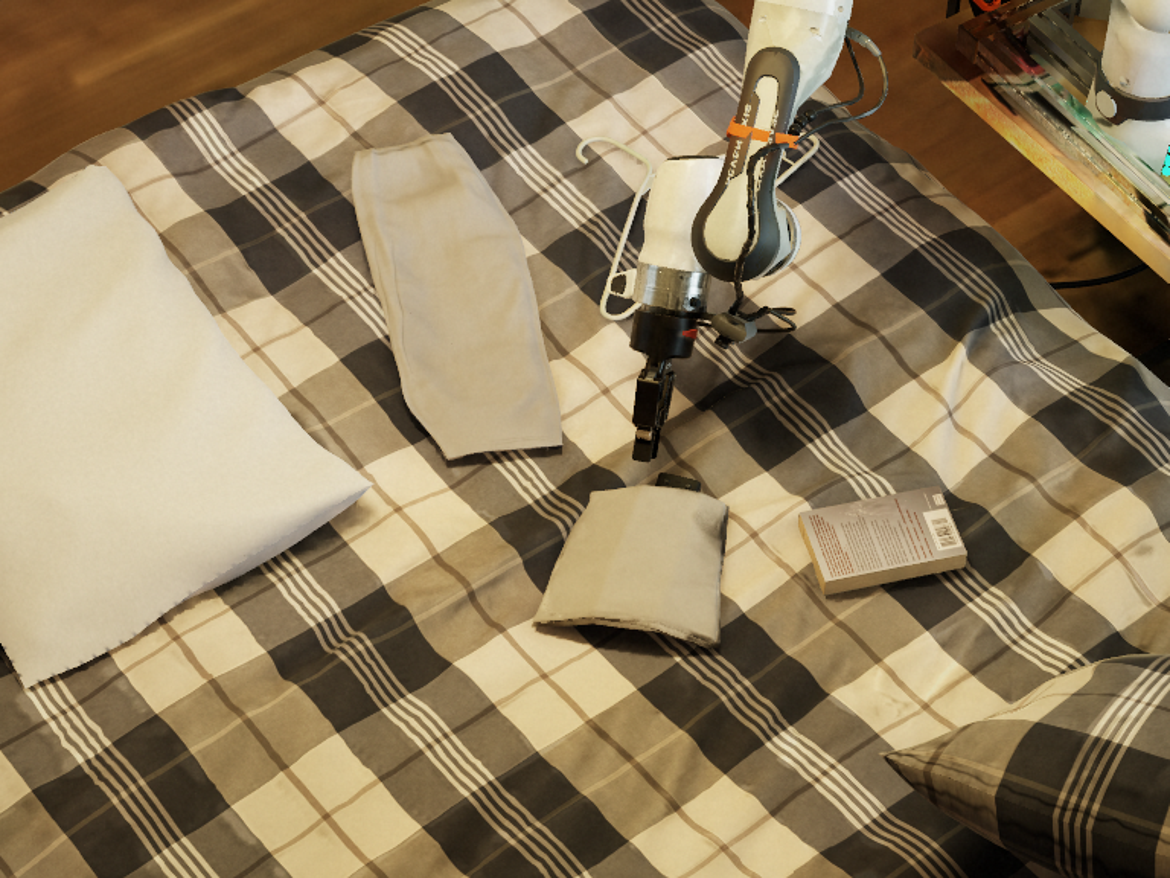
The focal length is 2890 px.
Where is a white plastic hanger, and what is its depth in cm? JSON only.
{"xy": [643, 188], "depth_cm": 371.8}
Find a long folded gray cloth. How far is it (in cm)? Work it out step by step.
Location: (447, 279)
Edges: (385, 318), (531, 281)
Apparent size = √((531 − 385)² + (318 − 281)²) = 151 px
Actual size ≈ 19.4 cm
Depth = focal length × actual size ÷ apparent size = 2890 × 19.4 ÷ 151 = 371.3 cm
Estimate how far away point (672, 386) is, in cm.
338.3
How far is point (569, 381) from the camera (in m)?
3.527
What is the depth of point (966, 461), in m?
3.464
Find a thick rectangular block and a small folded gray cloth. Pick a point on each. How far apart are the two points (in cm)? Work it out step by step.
Thick rectangular block: pixel (852, 560), depth ≈ 332.5 cm
Small folded gray cloth: pixel (628, 584), depth ≈ 328.1 cm
Gap in the image plane ≈ 25.9 cm
Depth gap = 332.5 − 328.1 = 4.4 cm
Distance = √(gap in the image plane² + depth gap²) = √(25.9² + 4.4²) = 26.3 cm
